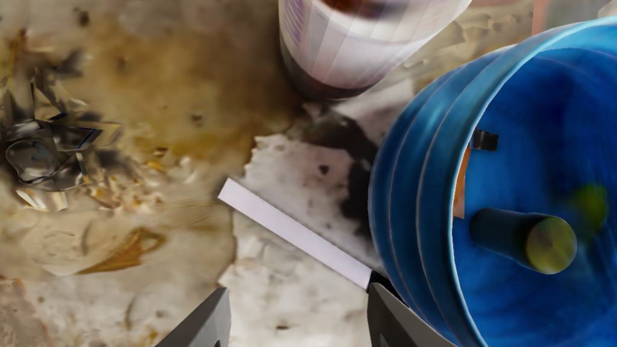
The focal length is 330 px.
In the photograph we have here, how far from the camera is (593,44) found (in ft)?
0.584

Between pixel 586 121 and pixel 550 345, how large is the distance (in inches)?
6.67

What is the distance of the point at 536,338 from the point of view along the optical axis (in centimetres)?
23.6

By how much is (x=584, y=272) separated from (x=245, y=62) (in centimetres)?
31.8

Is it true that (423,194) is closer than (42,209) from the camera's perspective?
Yes

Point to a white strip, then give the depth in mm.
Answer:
(347,263), 272 mm

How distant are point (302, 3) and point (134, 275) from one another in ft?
0.778

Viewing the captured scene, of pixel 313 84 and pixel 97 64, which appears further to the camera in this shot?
pixel 97 64

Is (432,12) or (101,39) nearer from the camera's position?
(432,12)

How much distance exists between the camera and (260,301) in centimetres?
26.9

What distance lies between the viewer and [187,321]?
0.078 metres

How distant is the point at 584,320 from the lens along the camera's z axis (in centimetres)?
23.3

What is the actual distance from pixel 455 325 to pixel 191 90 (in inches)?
9.46

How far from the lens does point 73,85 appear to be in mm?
254

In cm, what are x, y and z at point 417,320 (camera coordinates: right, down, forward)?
(2.6, 3.5, 7.7)

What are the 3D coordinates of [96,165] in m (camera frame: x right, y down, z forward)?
(-0.167, -0.006, 0.256)

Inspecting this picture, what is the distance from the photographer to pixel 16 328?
0.252m

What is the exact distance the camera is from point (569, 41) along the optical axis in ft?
0.573
